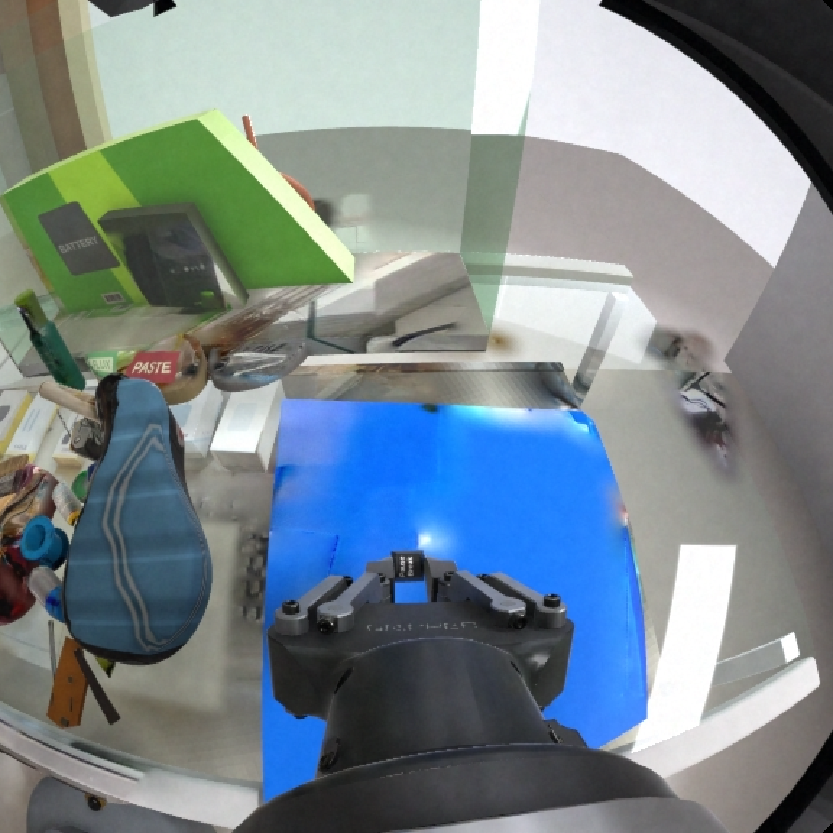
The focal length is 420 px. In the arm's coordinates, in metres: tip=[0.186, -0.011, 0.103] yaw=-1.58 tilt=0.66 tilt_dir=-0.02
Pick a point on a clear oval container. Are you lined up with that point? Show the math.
Clear oval container: pixel (253, 363)
Where the gripper would land, going straight down: (404, 582)
Offset right in the picture ≈ -0.139 m
Offset up in the picture ≈ 0.200 m
Picture right, in the arm's axes = (cos(yaw), sin(yaw)) = (cos(-1.58), sin(-1.58)) = (-0.009, -1.000)
Picture up, in the arm's axes = (-sin(yaw), cos(yaw)) = (1.000, -0.009)
Move = offset right × picture right + offset up × picture up = -0.139 × (-0.009, -1.000) + 0.200 × (1.000, -0.009) = (0.201, 0.137) m
Goal = tip + move = (0.186, -0.011) + (0.201, 0.137) = (0.387, 0.126) m
Distance to move = √(0.201² + 0.137²) = 0.243 m
Lined up (within 0.02 m)? 0.243 ≥ 0.02, so no
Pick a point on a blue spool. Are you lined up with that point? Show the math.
Blue spool: pixel (48, 548)
Where the gripper would land, going straight down: (404, 582)
Offset right in the picture ≈ -0.276 m
Offset up in the picture ≈ -0.011 m (measured parallel to the ground, though from here the point appears above the landing spot)
Picture right, in the arm's axes = (cos(yaw), sin(yaw)) = (cos(-1.58), sin(-1.58)) = (-0.009, -1.000)
Picture up, in the arm's axes = (-sin(yaw), cos(yaw)) = (1.000, -0.009)
Move = offset right × picture right + offset up × picture up = -0.276 × (-0.009, -1.000) + (-0.011) × (1.000, -0.009) = (-0.009, 0.276) m
Goal = tip + move = (0.186, -0.011) + (-0.009, 0.276) = (0.177, 0.265) m
Distance to move = √((-0.009)² + 0.276²) = 0.276 m
Lined up (within 0.02 m)? 0.276 ≥ 0.02, so no
